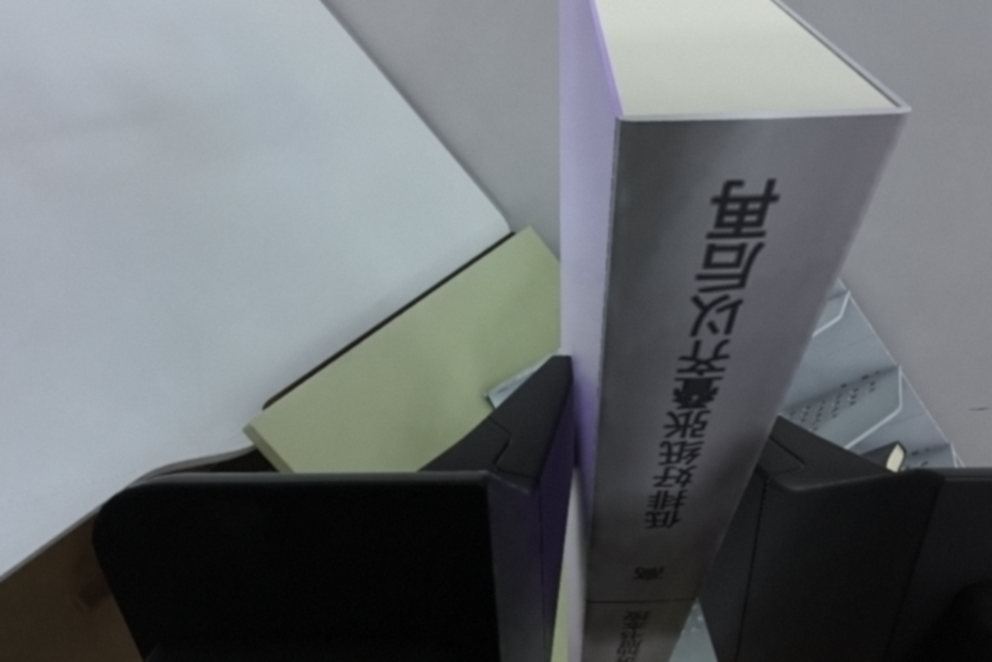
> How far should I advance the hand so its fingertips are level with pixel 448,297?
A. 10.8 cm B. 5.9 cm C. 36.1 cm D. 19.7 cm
C
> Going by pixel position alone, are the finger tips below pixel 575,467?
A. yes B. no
B
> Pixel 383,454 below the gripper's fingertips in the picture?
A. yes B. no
A
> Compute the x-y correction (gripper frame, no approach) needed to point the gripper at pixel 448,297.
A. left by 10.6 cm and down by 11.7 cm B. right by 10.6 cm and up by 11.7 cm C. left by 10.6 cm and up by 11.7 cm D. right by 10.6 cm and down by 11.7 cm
A
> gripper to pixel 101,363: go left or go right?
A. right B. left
B
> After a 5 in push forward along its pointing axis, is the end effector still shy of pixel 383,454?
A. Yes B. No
A
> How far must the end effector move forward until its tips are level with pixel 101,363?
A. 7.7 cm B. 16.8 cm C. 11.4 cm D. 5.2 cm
B
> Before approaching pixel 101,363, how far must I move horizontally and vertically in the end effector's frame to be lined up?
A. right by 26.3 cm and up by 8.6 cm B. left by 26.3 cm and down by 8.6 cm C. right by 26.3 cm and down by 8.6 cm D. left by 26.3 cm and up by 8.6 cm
B
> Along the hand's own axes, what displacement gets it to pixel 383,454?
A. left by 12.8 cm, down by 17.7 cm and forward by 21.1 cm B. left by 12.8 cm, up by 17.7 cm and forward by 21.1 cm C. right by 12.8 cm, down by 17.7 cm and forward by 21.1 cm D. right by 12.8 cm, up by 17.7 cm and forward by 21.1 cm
A
